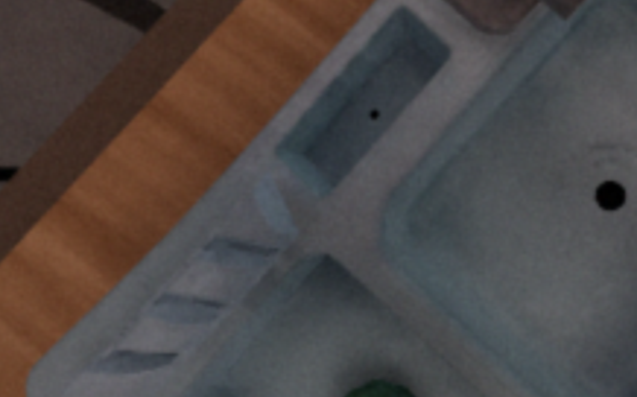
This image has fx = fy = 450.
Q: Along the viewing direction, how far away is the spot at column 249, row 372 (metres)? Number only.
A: 0.289
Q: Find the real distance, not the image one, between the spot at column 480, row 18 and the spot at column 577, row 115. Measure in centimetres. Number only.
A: 9.7
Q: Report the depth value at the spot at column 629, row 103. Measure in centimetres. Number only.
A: 22.1
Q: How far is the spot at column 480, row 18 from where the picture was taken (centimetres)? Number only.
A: 18.4
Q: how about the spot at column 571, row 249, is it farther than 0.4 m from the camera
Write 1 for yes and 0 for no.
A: 0
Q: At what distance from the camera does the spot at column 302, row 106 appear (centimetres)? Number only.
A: 22.0
